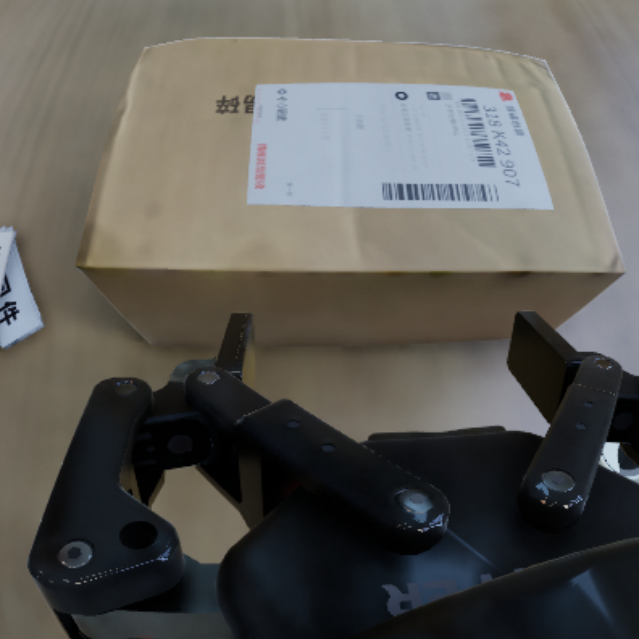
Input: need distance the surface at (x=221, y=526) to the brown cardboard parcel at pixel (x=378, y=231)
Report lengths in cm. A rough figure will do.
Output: 17 cm or so.
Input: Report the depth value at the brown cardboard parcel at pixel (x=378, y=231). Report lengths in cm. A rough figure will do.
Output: Close to 19 cm.
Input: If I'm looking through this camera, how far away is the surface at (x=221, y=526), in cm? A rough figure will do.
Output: 24 cm from the camera.
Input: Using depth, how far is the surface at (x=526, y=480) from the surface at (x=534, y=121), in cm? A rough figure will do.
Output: I'd say 20 cm.
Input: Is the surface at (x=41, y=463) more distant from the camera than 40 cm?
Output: no
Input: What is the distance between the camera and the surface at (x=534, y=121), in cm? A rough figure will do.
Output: I'd estimate 22 cm.
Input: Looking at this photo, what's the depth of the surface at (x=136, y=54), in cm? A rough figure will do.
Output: The camera is 36 cm from the surface at (x=136, y=54).
